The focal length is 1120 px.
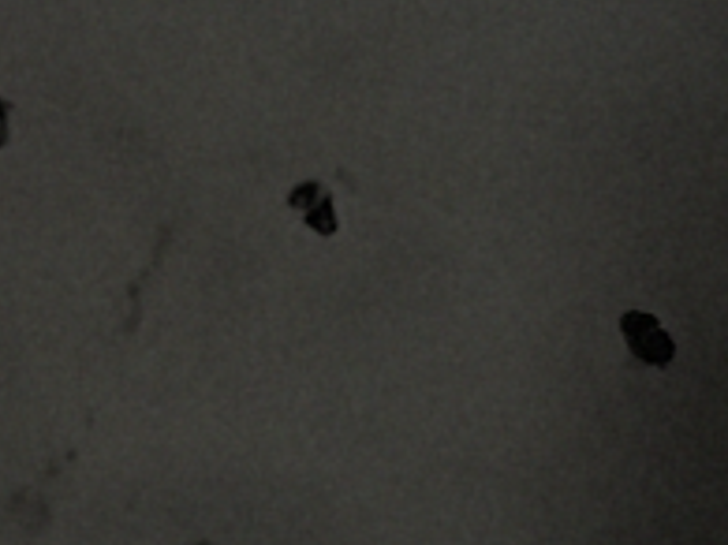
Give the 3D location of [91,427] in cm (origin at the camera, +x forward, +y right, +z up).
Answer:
(22.0, -5.1, -3.0)

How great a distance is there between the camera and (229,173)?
224 millimetres

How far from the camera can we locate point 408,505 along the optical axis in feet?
0.692

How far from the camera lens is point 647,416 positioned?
20.8cm

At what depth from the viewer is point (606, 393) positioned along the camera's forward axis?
0.687 ft

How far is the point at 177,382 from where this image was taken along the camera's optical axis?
220 millimetres

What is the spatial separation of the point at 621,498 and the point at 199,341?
0.086 metres

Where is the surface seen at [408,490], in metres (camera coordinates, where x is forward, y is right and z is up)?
(0.211, 0.009, -0.042)

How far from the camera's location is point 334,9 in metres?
0.226

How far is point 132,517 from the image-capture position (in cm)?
21.7

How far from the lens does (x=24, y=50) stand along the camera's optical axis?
23.2cm

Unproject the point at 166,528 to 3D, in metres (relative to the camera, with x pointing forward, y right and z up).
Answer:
(0.216, -0.037, -0.049)

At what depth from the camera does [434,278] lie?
0.216 m
